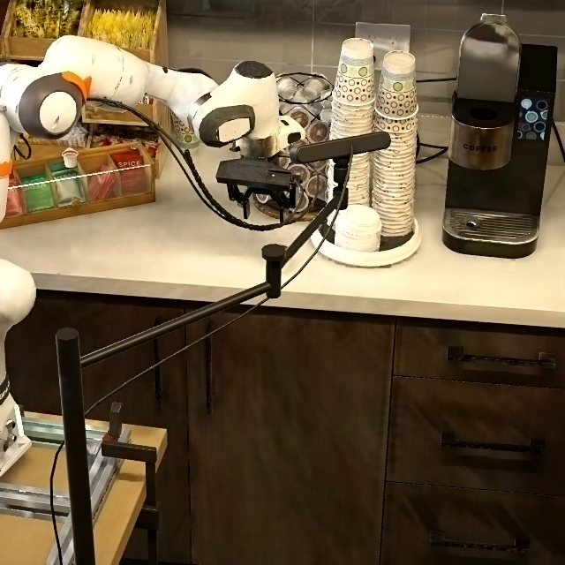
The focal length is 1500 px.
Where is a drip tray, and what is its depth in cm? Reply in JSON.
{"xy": [492, 231], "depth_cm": 308.7}
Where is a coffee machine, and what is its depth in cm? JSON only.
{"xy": [504, 178], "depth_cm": 311.1}
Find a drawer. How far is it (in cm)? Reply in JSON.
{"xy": [503, 442], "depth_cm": 313.3}
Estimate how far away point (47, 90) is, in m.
2.414
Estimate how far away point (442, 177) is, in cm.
336.5
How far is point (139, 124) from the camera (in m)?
3.266
